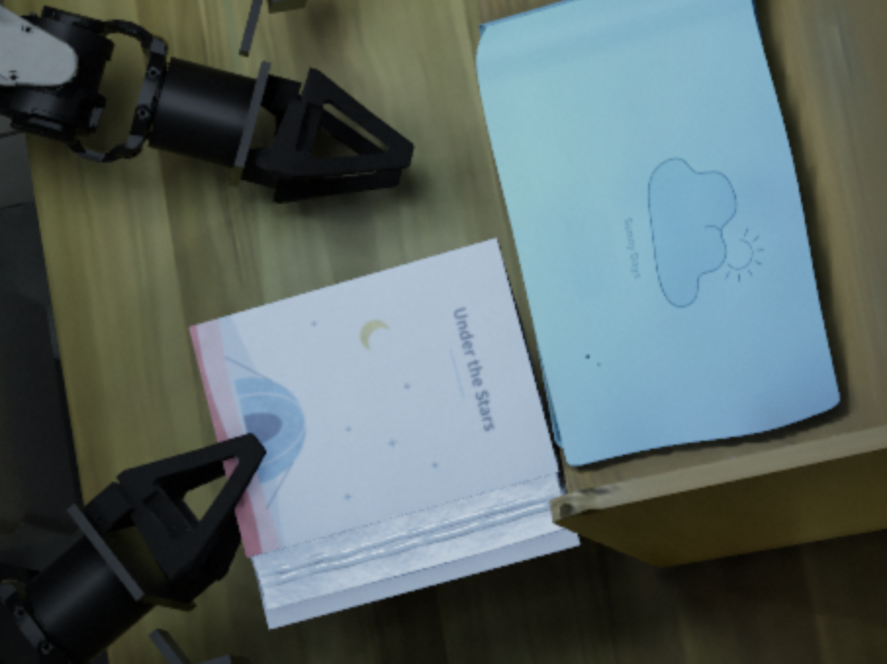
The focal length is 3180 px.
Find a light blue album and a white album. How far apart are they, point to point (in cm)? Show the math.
Light blue album: at (666, 151), depth ≈ 163.8 cm
White album: at (357, 459), depth ≈ 176.8 cm
Difference in the image plane ≈ 23.4 cm
Depth difference = 176.8 − 163.8 = 13.0 cm
Distance = √(difference in the image plane² + depth difference²) = √(23.4² + 13.0²) = 26.8 cm
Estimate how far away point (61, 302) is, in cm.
205.9
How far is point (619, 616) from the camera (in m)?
1.945
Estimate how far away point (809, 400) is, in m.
1.603
